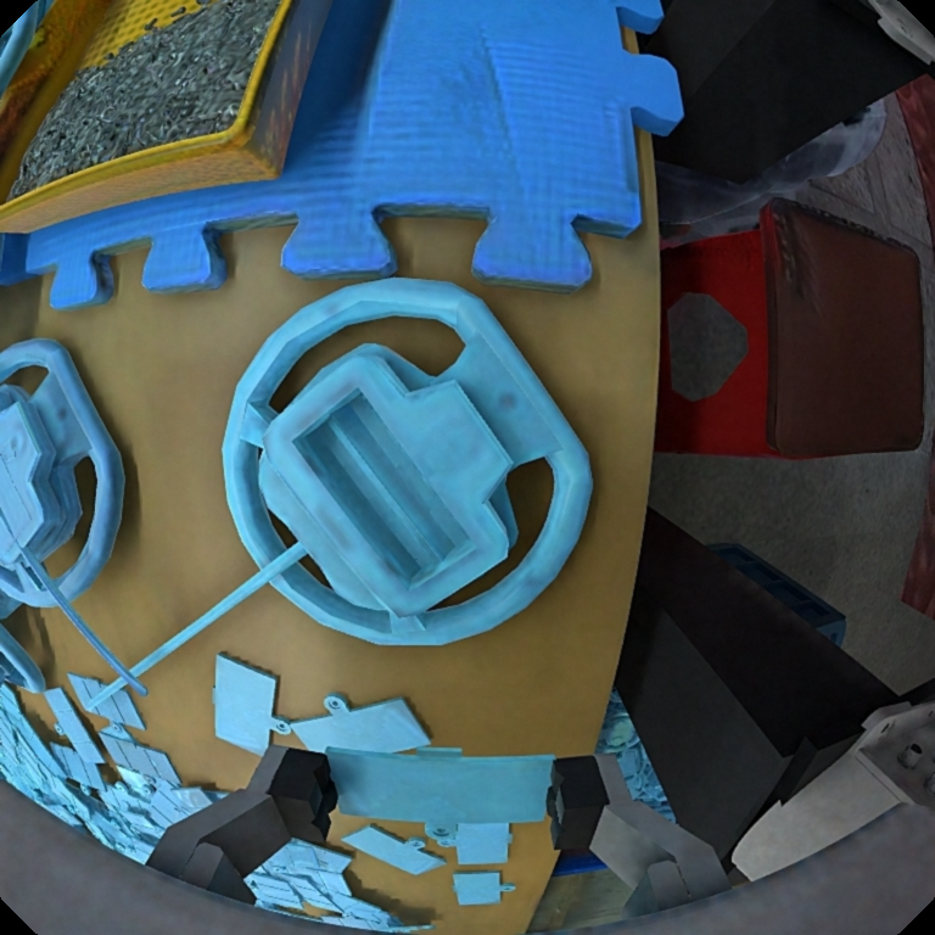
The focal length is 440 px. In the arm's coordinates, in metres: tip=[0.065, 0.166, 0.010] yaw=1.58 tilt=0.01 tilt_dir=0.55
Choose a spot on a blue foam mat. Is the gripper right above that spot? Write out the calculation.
Blue foam mat: at (516, 84)
Where the gripper would land: (447, 649)
Error right in the image ≈ 0.023 m
Error up in the image ≈ 0.184 m
Image right, in the arm's axes = (cos(yaw), sin(yaw)) = (cos(1.58), sin(1.58)) = (-0.009, 1.000)
Image up, in the arm's axes = (-sin(yaw), cos(yaw)) = (-1.000, -0.009)
Move = error right × image right + error up × image up = 0.023 × (-0.009, 1.000) + 0.184 × (-1.000, -0.009) = (-0.184, 0.021) m
Goal = tip + move = (0.065, 0.166) + (-0.184, 0.021) = (-0.119, 0.187) m
Length of the move = √((-0.184)² + 0.021²) = 0.185 m
Lined up (within 0.02 m)? 0.185 ≥ 0.02, so no
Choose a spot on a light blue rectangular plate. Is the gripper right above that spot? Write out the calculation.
Light blue rectangular plate: at (68, 716)
Where the gripper would land: (447, 649)
Error right in the image ≈ -0.227 m
Error up in the image ≈ -0.083 m
Image right, in the arm's axes = (cos(yaw), sin(yaw)) = (cos(1.58), sin(1.58)) = (-0.009, 1.000)
Image up, in the arm's axes = (-sin(yaw), cos(yaw)) = (-1.000, -0.009)
Move = error right × image right + error up × image up = -0.227 × (-0.009, 1.000) + (-0.083) × (-1.000, -0.009) = (0.085, -0.226) m
Goal = tip + move = (0.065, 0.166) + (0.085, -0.226) = (0.150, -0.060) m
Length of the move = √(0.085² + (-0.226)²) = 0.241 m
Lined up (within 0.02 m)? 0.241 ≥ 0.02, so no
